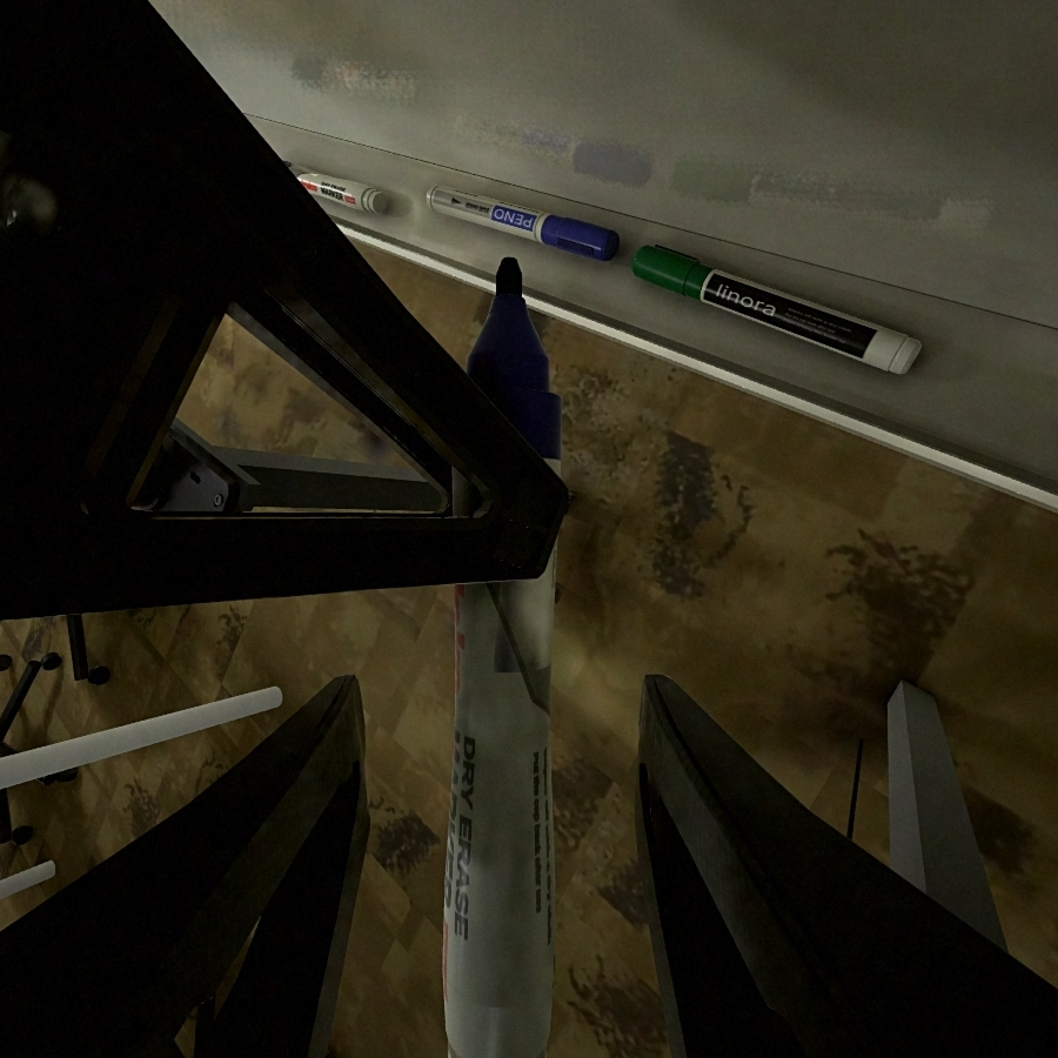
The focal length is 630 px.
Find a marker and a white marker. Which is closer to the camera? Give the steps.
Marker: pixel (507, 993), depth ≈ 8.6 cm
White marker: pixel (347, 191), depth ≈ 43.0 cm
Depths: 8.6 < 43.0
Closer: marker
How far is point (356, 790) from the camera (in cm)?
8.9
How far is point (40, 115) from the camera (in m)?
0.062
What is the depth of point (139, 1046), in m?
0.044
